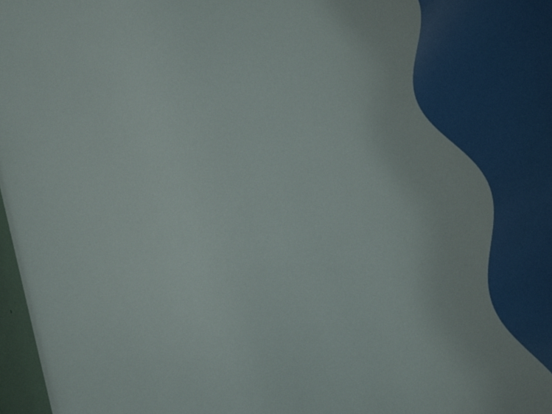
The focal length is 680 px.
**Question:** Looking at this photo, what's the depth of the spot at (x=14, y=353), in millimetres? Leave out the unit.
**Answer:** 825

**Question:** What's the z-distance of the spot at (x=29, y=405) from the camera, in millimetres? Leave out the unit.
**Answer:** 826

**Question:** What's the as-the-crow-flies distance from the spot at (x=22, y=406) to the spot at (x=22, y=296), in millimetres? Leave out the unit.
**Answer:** 177

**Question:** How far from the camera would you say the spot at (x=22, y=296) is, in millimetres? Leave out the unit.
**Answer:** 924

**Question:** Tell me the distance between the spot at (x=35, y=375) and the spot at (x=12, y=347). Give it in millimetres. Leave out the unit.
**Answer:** 74

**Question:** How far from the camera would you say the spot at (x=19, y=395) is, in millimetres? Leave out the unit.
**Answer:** 800

